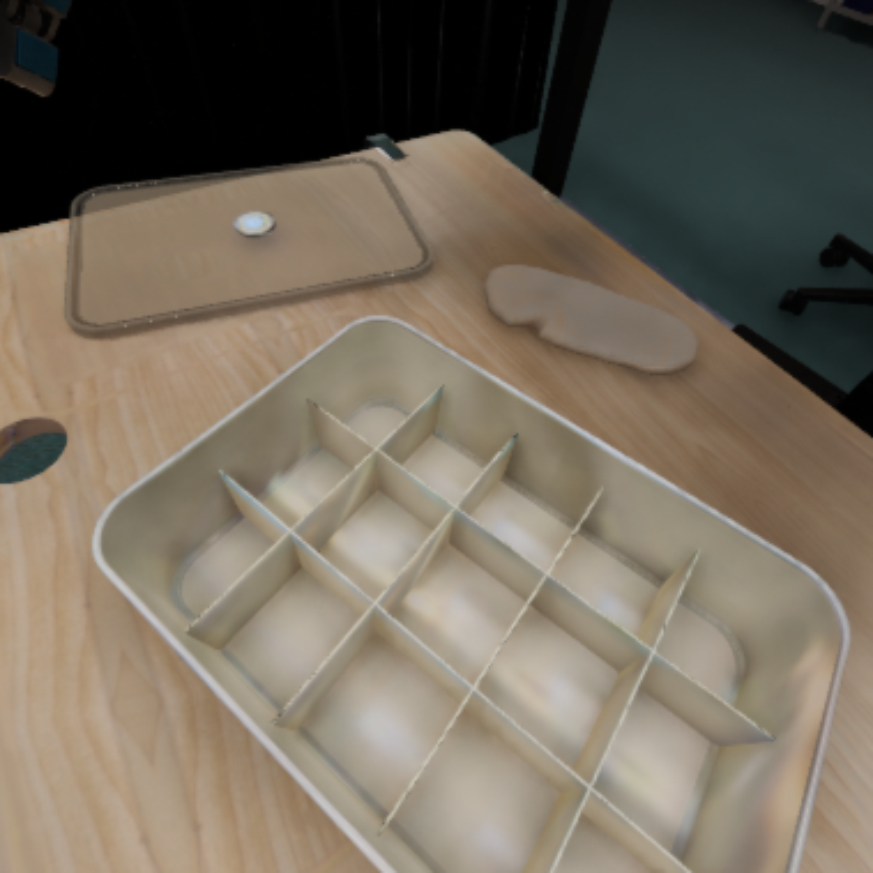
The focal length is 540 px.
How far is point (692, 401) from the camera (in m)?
0.41
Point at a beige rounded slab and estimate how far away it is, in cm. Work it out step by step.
Position in the image: (632, 323)
Edge pixels: (483, 284), (695, 355)
Apparent size = √((695 − 483)² + (355 − 284)²) = 224 px
True size ≈ 18.3 cm
Distance = focal length × true size ÷ apparent size = 540 × 18.3 ÷ 224 = 44.1 cm
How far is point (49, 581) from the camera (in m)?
0.29
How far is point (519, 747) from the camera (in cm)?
24.3
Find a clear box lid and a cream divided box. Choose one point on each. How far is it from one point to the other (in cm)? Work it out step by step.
Clear box lid: pixel (360, 217), depth ≈ 52.1 cm
Cream divided box: pixel (498, 676), depth ≈ 27.7 cm
Offset across the image ≈ 33.4 cm
Depth offset = 52.1 − 27.7 = 24.4 cm
Distance = √(offset across the image² + depth offset²) = √(33.4² + 24.4²) = 41.4 cm
